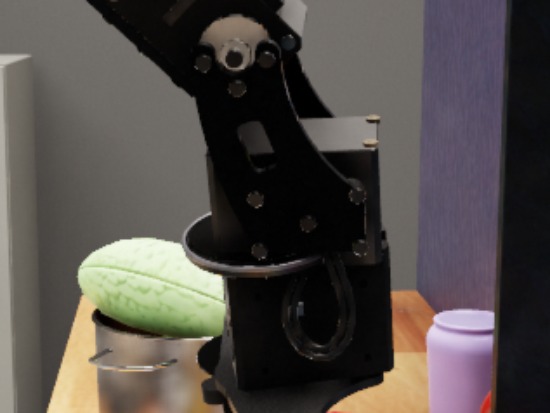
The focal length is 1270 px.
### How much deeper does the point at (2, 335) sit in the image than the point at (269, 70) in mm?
About 1936 millimetres

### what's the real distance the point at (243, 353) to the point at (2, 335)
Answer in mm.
About 1965 millimetres

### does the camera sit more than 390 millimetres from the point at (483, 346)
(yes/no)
Yes

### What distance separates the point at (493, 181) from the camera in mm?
About 731 millimetres

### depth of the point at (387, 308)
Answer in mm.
About 361 millimetres

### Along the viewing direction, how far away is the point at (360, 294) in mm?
About 358 millimetres

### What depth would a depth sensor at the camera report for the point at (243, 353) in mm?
About 360 millimetres

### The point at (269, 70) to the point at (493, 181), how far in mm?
About 429 millimetres

